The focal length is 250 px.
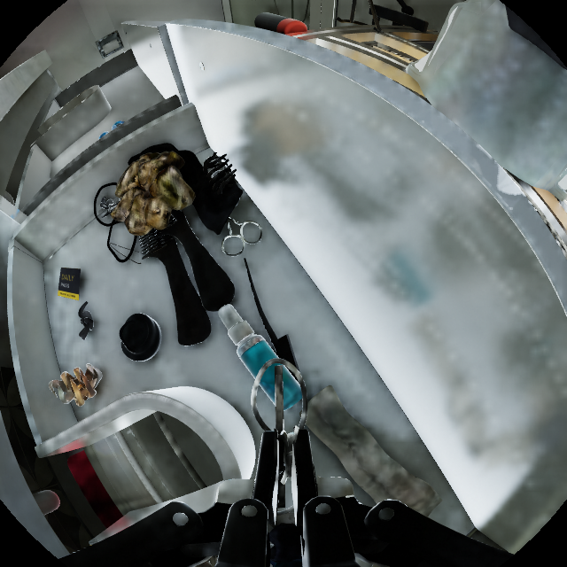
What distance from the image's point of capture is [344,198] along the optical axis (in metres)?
0.11

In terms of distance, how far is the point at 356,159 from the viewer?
0.09 m

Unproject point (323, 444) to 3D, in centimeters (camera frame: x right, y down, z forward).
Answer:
(3.6, 14.4, 18.6)

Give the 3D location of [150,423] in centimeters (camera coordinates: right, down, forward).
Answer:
(-19.2, 20.1, 27.7)

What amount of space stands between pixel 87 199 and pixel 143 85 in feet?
1.54

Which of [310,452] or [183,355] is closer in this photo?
[310,452]

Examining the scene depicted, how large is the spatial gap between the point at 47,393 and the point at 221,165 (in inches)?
13.02

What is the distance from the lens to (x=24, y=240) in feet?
0.68

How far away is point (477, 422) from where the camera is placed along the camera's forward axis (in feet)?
0.29

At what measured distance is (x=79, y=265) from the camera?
0.25m

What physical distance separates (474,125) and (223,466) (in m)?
0.27

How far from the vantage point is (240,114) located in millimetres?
153

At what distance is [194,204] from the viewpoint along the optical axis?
9.93 inches

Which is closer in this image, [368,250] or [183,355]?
[368,250]

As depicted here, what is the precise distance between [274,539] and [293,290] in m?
0.24

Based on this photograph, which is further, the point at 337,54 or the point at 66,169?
the point at 66,169

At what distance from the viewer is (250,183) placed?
238mm
